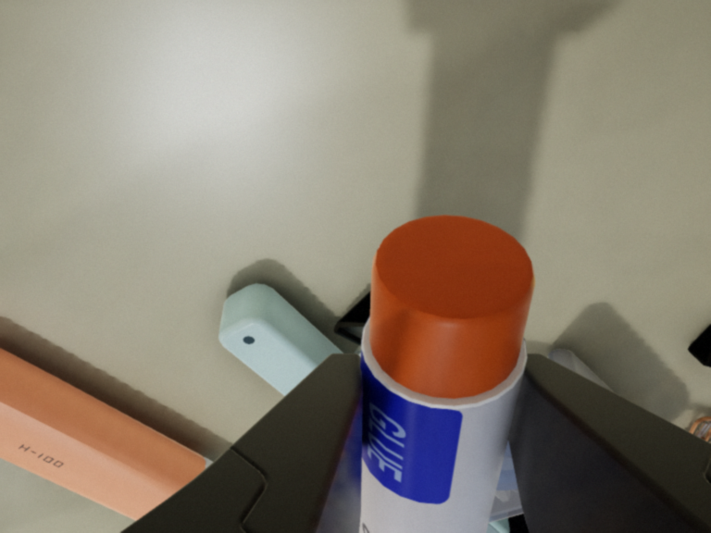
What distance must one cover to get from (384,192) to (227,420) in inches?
3.23

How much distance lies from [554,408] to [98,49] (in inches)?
3.74

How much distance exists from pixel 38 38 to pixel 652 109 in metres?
0.107

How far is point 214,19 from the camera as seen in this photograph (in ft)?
0.423

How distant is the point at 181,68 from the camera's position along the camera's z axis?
0.135 meters

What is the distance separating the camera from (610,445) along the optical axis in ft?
0.247

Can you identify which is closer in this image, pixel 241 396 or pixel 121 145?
pixel 121 145

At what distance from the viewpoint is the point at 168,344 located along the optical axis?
7.16 inches

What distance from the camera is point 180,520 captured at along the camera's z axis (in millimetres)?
60

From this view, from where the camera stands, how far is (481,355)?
0.086m

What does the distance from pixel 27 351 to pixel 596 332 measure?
13.1cm

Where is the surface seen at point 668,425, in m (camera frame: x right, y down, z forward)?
(0.032, 0.016, 0.080)

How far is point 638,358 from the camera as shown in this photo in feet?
0.608

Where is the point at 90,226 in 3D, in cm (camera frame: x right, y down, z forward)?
(-5.3, -0.8, 15.8)

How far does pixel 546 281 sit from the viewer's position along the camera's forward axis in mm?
169

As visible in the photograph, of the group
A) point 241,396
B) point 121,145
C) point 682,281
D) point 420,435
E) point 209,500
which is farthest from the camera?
point 241,396

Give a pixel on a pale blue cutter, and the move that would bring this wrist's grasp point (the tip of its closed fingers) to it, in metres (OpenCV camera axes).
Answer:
(248, 319), offset (-0.031, -0.006, 0.050)

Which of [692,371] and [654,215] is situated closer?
[654,215]
